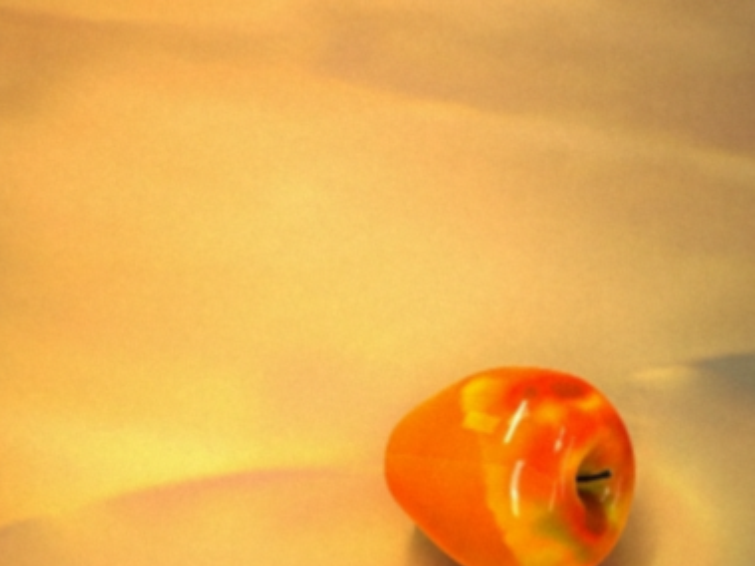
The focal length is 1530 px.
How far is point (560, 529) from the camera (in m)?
0.522
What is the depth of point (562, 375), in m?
0.545
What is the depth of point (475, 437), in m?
0.528
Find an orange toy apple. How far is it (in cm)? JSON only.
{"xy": [522, 439], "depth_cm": 52.1}
